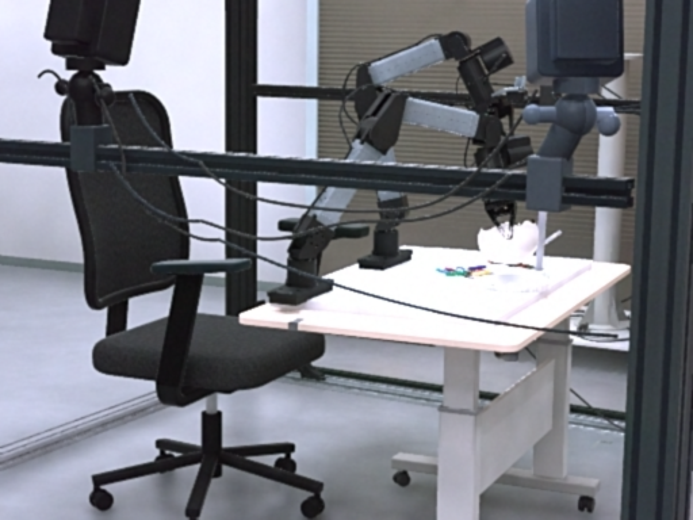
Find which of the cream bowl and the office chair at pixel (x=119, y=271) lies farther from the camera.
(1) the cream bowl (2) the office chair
2
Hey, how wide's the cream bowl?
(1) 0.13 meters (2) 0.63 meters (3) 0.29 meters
1
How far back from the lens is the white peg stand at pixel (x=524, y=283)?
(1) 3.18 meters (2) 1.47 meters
1
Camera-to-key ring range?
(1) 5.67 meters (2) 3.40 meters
2
